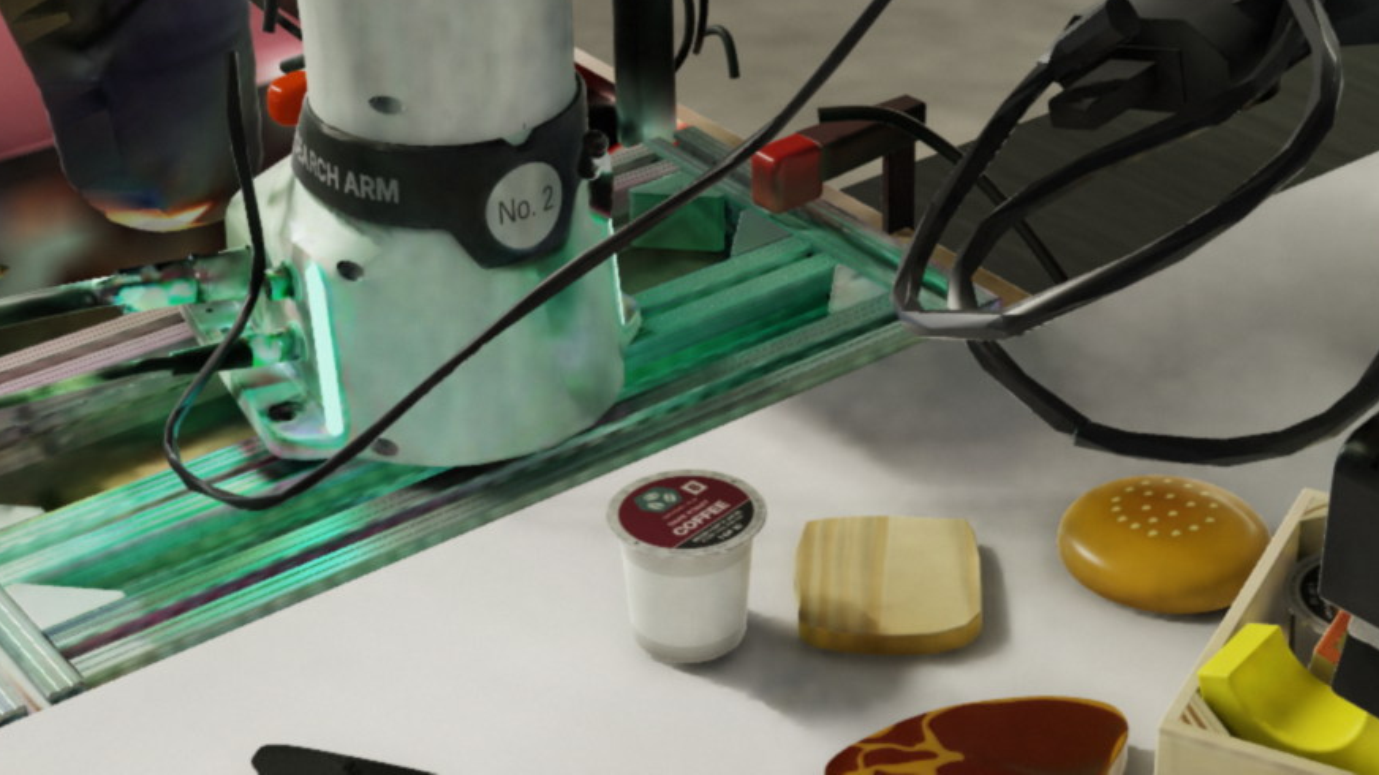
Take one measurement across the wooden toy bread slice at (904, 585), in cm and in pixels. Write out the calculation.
Actual size ≈ 6.1 cm
Edges: (793, 585), (982, 585)
Size in pixels = 982 − 793 = 189 px
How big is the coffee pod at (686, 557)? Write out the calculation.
Actual size ≈ 6.1 cm
Edges: (686, 470), (686, 662)
Size in pixels = 662 − 470 = 192 px
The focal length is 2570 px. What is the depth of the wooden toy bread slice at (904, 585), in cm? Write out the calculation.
Depth = focal length × actual size ÷ size in pixels = 2570 × 6.1 ÷ 189 = 82.9 cm
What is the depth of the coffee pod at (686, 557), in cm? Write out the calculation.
Depth = focal length × actual size ÷ size in pixels = 2570 × 6.1 ÷ 192 = 81.7 cm
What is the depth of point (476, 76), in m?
1.011
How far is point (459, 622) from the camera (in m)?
0.832
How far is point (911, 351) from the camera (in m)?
0.989
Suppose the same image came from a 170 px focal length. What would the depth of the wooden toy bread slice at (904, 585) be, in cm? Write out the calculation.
Depth = focal length × actual size ÷ size in pixels = 170 × 6.1 ÷ 189 = 5.5 cm
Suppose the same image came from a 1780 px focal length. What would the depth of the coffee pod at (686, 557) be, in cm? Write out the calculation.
Depth = focal length × actual size ÷ size in pixels = 1780 × 6.1 ÷ 192 = 56.6 cm
